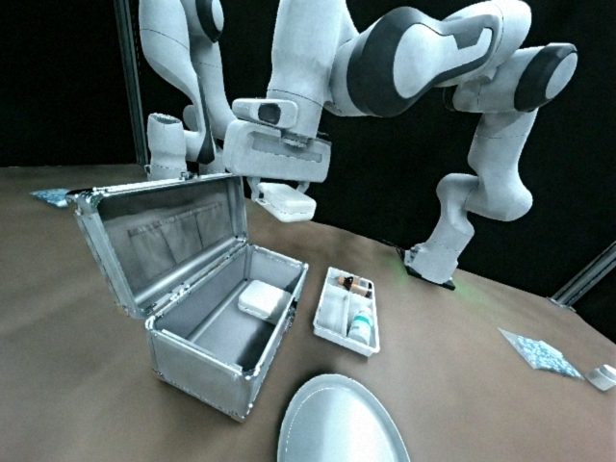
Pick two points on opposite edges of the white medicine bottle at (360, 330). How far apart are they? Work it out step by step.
True size ≈ 7.5 cm
Opposite edges: (357, 341), (366, 311)
Apparent size = √((366 - 357)² + (341 - 311)²) = 31 px
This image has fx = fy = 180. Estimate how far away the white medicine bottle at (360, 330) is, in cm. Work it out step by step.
Depth = focal length × true size / apparent size = 180 × 7.5 / 31 = 43.5 cm
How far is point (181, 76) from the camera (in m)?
0.526
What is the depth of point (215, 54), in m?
0.654
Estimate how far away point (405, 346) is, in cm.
43.8
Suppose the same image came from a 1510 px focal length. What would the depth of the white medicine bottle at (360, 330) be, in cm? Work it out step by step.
Depth = focal length × true size / apparent size = 1510 × 7.5 / 31 = 365.3 cm
